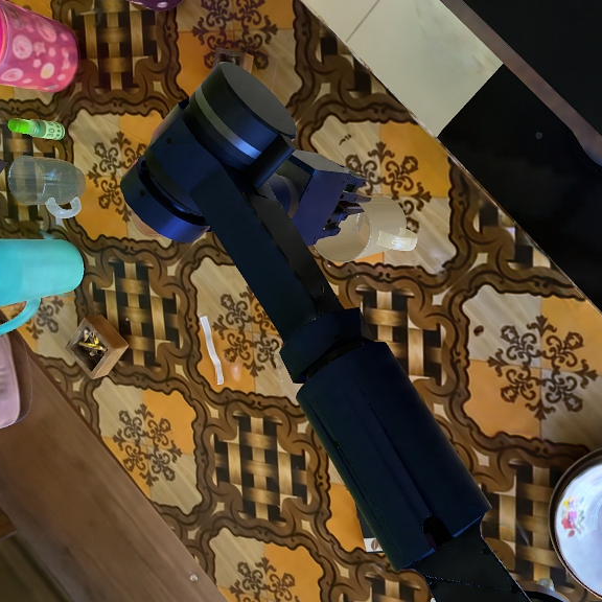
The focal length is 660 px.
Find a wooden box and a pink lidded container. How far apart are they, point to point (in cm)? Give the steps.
Wooden box: at (99, 326), depth: about 108.8 cm
Pink lidded container: at (37, 65), depth: about 99.0 cm
Offset across the image: about 40.2 cm
Depth offset = 108.8 - 99.0 = 9.8 cm
Straight-line distance = sqrt(offset across the image^2 + depth offset^2) = sqrt(40.2^2 + 9.8^2) = 41.4 cm
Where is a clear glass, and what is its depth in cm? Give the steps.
Position in the image: (66, 180)
Opposite edges: (39, 204), (56, 159)
Apparent size = sqrt((56 - 39)^2 + (204 - 159)^2) = 48 px
True size: about 7.9 cm
Depth = focal length * true size / apparent size = 660 * 7.9 / 48 = 108.6 cm
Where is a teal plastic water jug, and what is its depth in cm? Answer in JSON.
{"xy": [42, 274], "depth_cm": 102.6}
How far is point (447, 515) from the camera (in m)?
0.313
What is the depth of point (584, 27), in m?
0.297
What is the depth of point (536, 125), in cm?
122.4
